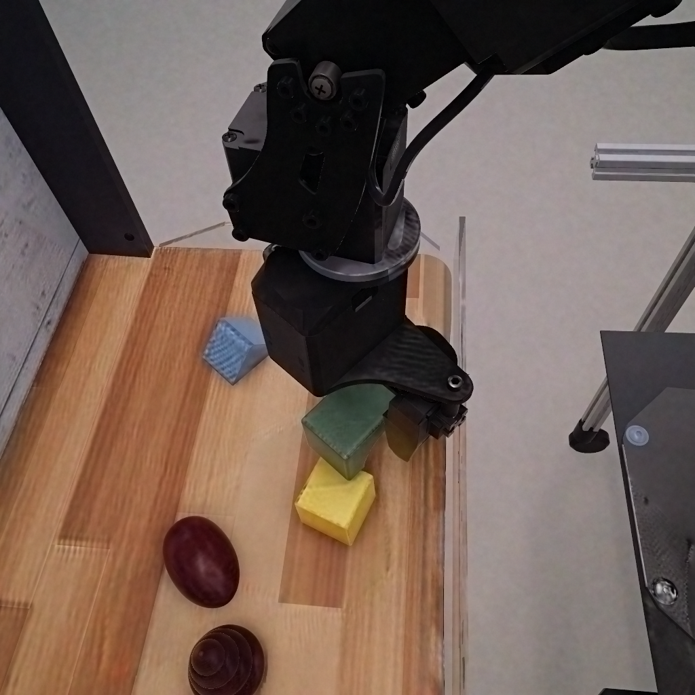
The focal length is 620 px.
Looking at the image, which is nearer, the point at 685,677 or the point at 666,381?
the point at 685,677

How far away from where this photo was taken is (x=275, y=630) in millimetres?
289

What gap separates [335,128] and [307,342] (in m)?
0.07

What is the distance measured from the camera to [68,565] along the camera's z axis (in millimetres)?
310

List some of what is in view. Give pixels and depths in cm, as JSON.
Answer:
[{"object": "blue triangular roof block", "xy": [238, 355], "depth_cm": 35.7}, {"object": "dark red egg", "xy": [214, 573], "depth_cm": 29.2}, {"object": "dark red cone", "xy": [234, 654], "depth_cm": 25.3}, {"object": "yellow block", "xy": [326, 489], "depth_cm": 29.5}]

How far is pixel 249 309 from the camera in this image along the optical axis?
0.39 meters

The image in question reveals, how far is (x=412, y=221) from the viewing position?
0.631 feet

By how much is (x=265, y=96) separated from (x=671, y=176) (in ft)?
1.32

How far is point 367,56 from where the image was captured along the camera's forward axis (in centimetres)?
12.6

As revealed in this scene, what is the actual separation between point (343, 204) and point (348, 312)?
43 millimetres

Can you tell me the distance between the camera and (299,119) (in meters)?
0.14

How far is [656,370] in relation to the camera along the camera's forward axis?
1.063 feet

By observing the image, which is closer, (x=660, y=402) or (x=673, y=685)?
(x=673, y=685)

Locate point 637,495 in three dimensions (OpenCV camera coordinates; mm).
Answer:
(135, 69, 287)

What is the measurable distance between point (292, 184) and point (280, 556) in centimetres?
21.1

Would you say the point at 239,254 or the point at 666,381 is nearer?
the point at 666,381

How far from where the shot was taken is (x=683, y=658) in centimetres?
25.4

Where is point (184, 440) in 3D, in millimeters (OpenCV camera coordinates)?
(-91, 52, 344)
